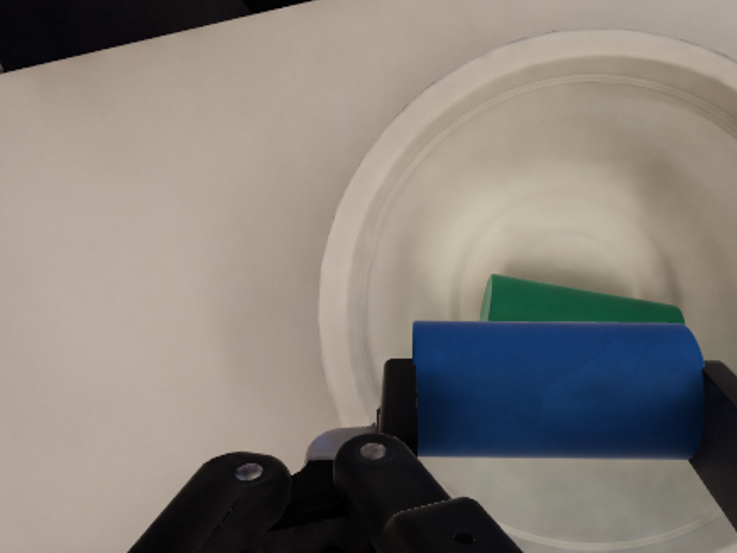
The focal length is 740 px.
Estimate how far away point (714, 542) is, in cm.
20.1
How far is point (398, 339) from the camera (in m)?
0.239
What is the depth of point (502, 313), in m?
0.224
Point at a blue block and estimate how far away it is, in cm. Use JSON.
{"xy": [494, 366], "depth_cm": 15.2}
